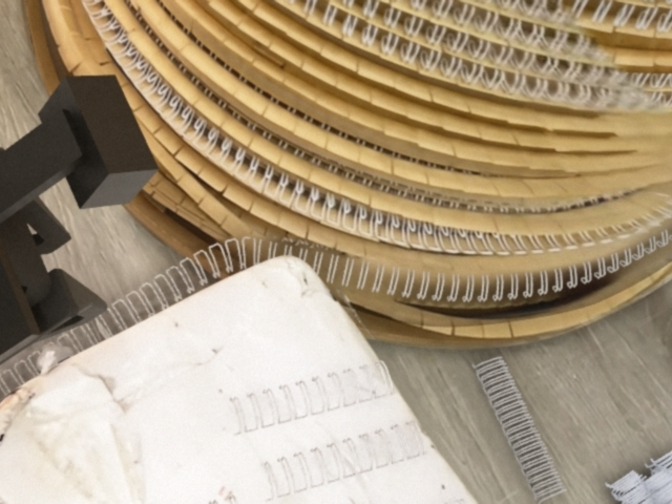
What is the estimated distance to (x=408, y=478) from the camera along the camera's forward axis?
1.963 feet

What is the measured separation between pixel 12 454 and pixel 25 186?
0.554 ft

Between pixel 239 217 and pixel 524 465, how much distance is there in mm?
210

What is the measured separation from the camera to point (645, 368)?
736mm

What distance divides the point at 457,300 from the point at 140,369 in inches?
7.50

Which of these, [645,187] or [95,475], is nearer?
[95,475]

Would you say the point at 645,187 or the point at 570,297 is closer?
the point at 645,187

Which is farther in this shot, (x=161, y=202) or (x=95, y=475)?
(x=161, y=202)

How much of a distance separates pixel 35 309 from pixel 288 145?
0.169m

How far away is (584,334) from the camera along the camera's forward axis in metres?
0.737

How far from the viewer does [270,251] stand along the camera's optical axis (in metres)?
0.670

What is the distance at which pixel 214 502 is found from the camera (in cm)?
57.0

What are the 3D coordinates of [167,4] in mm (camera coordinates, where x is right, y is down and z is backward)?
(-80, -118, -585)

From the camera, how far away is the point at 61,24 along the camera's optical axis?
69.2 centimetres

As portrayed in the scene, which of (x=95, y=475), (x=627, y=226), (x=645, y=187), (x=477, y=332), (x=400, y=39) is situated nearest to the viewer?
(x=400, y=39)

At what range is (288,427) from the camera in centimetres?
59.6

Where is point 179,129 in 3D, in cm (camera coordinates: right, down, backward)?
(-8.3, -6.4, -64.7)

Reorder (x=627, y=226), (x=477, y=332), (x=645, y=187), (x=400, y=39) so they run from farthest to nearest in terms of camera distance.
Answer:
1. (x=477, y=332)
2. (x=627, y=226)
3. (x=645, y=187)
4. (x=400, y=39)

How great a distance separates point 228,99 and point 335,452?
7.05 inches

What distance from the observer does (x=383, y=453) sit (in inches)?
23.65

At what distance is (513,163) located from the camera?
56.3 cm

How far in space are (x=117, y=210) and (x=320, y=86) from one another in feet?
0.666

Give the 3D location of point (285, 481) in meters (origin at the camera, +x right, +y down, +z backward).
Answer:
(-0.024, 0.109, -0.584)
